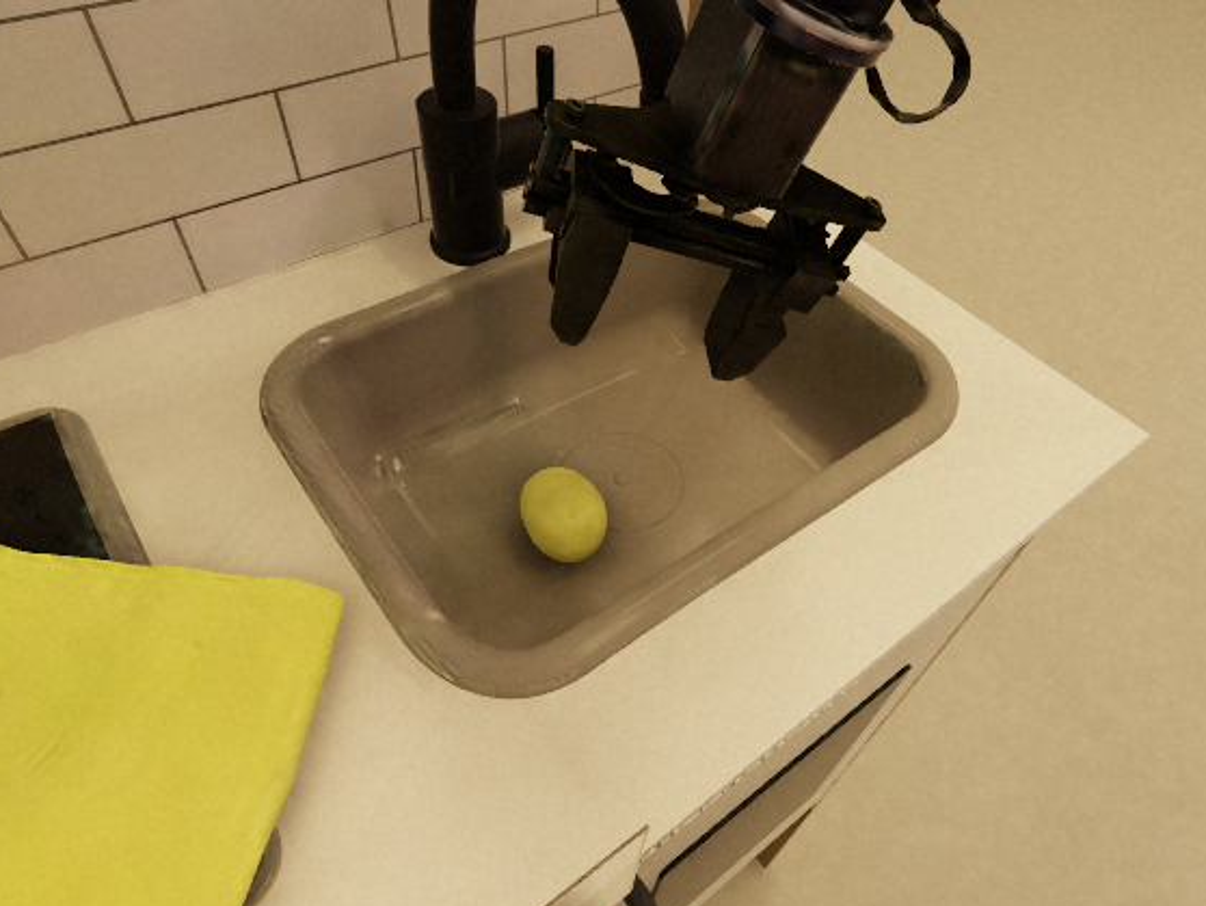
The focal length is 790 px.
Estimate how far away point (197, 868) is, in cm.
18.3
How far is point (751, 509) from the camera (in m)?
0.358
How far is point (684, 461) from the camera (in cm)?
37.3
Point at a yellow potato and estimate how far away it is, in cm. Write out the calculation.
Pixel: (567, 533)
Opposite edges: (542, 471), (585, 557)
Size in the image = √((585 − 542)² + (557 − 471)²) = 96 px
True size ≈ 4.0 cm
Distance from the camera = focal length × true size / size in the image = 790 × 4.0 / 96 = 32.9 cm
